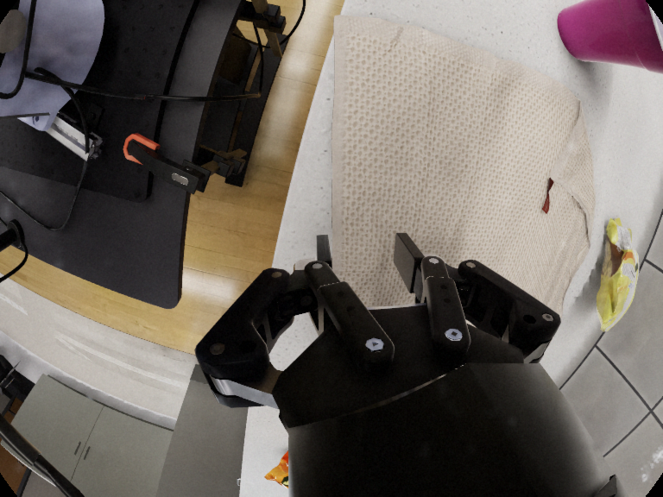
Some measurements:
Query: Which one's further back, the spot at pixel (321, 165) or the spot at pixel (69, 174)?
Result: the spot at pixel (69, 174)
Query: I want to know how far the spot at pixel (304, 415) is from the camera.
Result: 6 centimeters
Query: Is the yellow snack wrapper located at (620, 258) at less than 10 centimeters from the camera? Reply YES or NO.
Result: NO
